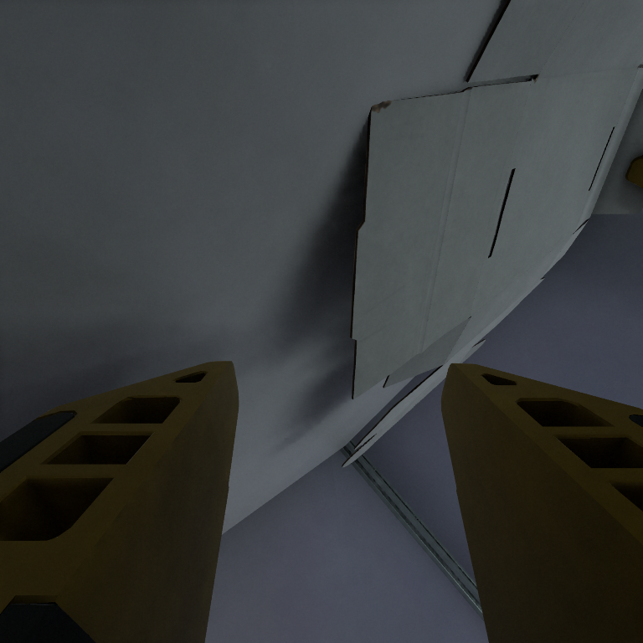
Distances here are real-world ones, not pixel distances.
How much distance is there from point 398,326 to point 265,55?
0.098 metres

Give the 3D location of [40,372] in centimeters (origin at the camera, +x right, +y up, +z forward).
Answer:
(-5.6, -1.0, 7.7)

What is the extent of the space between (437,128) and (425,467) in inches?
33.67

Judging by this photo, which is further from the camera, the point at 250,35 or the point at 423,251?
the point at 423,251

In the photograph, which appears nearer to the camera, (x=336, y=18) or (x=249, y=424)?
(x=336, y=18)

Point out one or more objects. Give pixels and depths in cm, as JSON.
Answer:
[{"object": "white cardboard box", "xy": [436, 312], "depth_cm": 16.0}]

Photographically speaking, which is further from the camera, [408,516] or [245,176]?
[408,516]

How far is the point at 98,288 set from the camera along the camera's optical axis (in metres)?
0.071

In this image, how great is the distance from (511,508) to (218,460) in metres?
0.055

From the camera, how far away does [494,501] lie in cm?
6.9

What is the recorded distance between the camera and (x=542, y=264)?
25.4 centimetres

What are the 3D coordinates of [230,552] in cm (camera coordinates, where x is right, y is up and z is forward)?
(-12.1, -30.9, 51.5)

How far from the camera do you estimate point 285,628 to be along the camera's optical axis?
1.593ft

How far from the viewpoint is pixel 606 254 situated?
2.359 ft

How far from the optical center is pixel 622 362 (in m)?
0.705

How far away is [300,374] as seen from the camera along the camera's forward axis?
0.669 feet

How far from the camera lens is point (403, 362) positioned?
15.6cm

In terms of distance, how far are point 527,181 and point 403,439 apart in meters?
0.782
